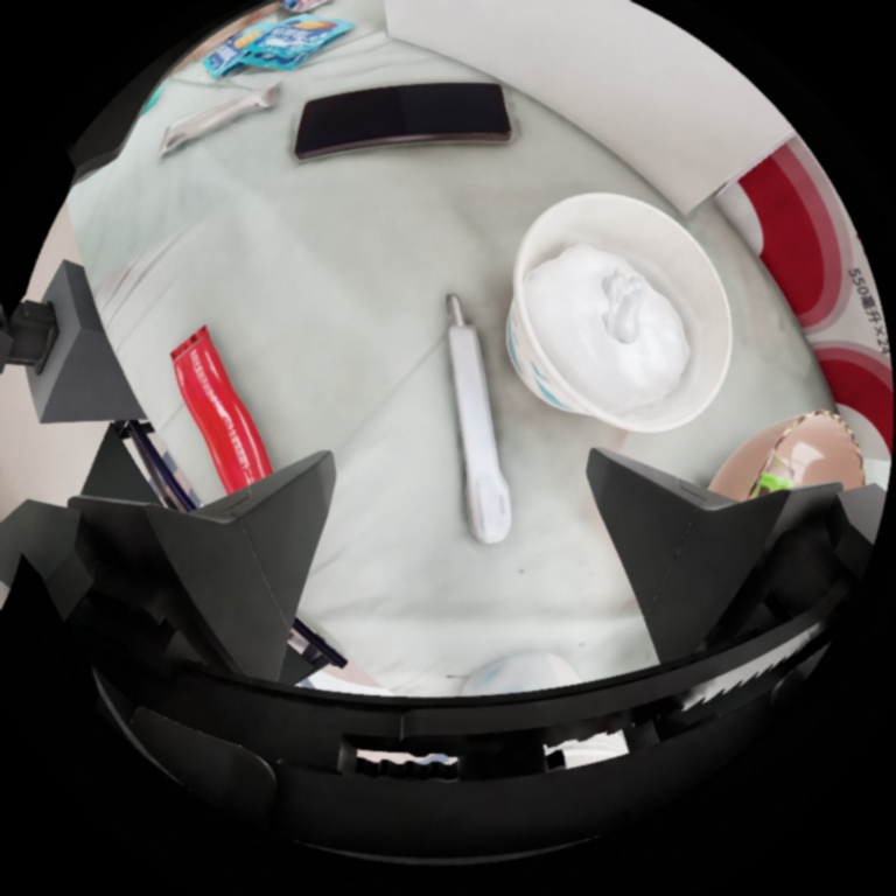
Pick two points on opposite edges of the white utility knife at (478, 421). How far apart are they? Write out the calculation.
True span ≈ 12.7 cm
Edge pixels: (467, 325), (493, 542)
Span in the image = √((493 - 467)² + (542 - 325)²) = 219 px
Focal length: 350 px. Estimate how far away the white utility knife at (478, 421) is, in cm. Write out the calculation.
Distance = focal length × true span / span in the image = 350 × 12.7 / 219 = 20.3 cm
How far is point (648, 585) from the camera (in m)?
0.078
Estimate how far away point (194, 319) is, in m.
0.198
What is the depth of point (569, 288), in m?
0.146
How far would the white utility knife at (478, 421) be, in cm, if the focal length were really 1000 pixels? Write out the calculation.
Distance = focal length × true span / span in the image = 1000 × 12.7 / 219 = 58.0 cm
